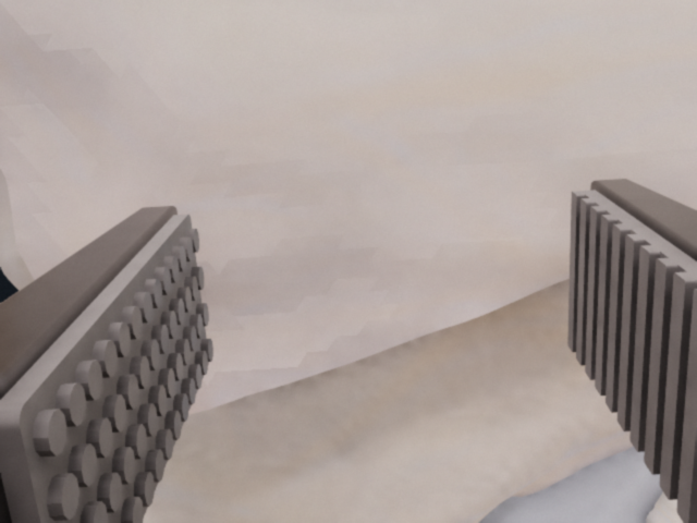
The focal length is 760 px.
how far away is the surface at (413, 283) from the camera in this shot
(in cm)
around 16.7 centimetres

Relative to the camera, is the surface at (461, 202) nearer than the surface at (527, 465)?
yes

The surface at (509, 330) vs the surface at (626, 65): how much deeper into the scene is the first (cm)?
around 4.7 centimetres

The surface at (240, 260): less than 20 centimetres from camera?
yes

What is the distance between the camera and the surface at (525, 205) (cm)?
around 16.4 centimetres

